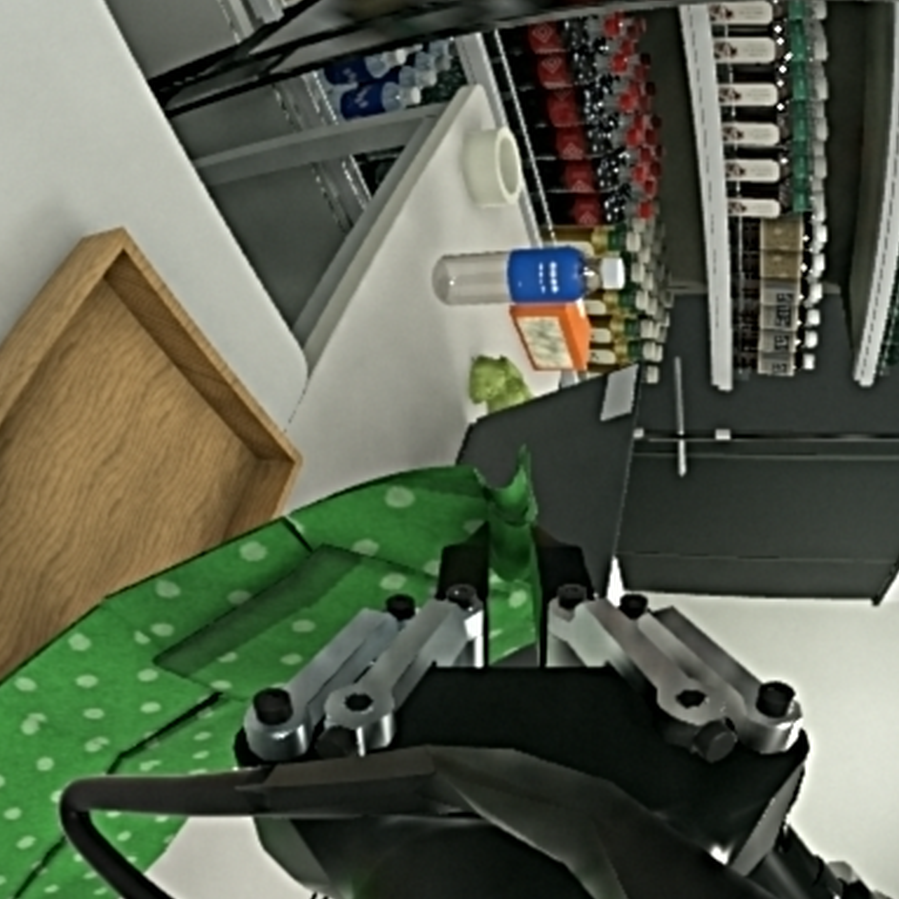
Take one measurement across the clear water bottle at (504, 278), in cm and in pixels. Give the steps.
Physical size: about 21.0 cm
Endpoints: (432, 283), (624, 270)
Apparent size = sqrt((624 - 432)^2 + (283 - 270)^2) = 192 px
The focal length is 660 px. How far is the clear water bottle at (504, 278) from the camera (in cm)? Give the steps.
Distance from the camera = focal length * physical size / apparent size = 660 * 21.0 / 192 = 72.2 cm
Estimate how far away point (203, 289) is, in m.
0.405
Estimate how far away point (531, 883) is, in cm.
5.5
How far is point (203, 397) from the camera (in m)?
0.402
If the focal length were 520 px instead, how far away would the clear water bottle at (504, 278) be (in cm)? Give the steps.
Distance from the camera = focal length * physical size / apparent size = 520 * 21.0 / 192 = 56.9 cm
